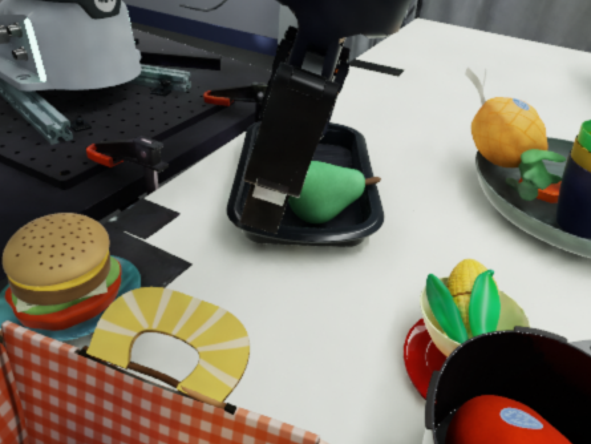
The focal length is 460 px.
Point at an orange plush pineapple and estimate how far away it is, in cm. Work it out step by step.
Pixel: (505, 137)
Edges: (466, 70), (546, 187)
Apparent size = sqrt((546 - 466)^2 + (187 - 70)^2) = 142 px
Actual size: about 18.0 cm
Depth = focal length * actual size / apparent size = 460 * 18.0 / 142 = 58.3 cm
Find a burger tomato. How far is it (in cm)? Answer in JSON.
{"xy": [56, 321], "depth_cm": 33.3}
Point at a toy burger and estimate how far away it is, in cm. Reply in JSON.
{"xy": [48, 239], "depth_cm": 33.3}
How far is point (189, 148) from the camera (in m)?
0.601
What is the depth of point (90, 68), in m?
0.592
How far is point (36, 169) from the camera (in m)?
0.504
